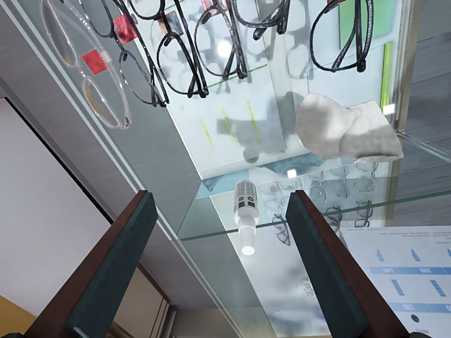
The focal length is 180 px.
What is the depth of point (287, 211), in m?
0.105
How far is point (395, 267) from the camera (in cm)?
25.0
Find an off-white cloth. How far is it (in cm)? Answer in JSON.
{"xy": [330, 136], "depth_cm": 21.3}
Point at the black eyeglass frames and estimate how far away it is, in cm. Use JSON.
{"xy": [176, 61], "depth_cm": 18.2}
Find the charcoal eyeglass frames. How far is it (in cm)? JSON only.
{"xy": [121, 27], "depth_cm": 18.7}
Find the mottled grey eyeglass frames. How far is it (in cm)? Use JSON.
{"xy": [220, 58], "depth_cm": 18.2}
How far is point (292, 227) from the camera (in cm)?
9.7
